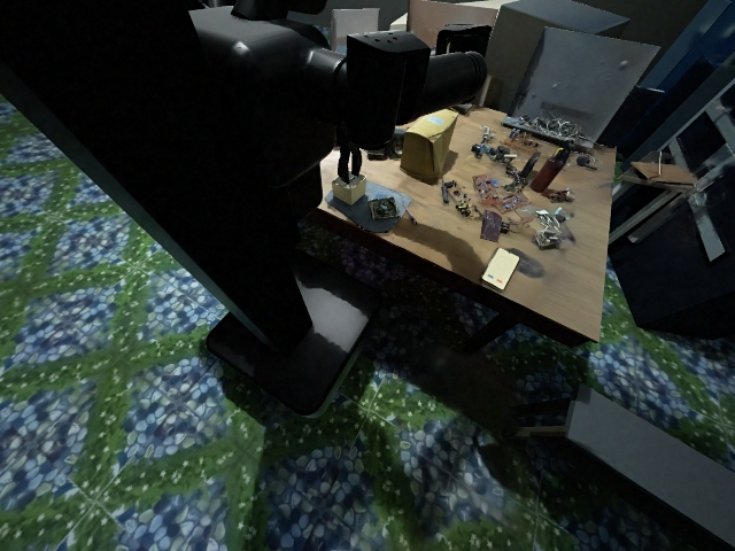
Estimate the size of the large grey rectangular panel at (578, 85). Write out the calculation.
Actual size ≈ 42.1 cm
Endpoints: (529, 63), (621, 104)
Size in pixels = sqrt((621 - 529)^2 + (104 - 63)^2) = 101 px
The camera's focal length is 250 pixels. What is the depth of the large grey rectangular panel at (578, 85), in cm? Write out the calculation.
Distance from the camera = focal length * actual size / size in pixels = 250 * 42.1 / 101 = 104.2 cm
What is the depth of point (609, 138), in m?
1.184
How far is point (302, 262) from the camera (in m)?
1.289
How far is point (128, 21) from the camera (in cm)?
24.9
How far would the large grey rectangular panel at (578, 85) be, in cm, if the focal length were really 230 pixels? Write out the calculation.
Distance from the camera = focal length * actual size / size in pixels = 230 * 42.1 / 101 = 95.9 cm
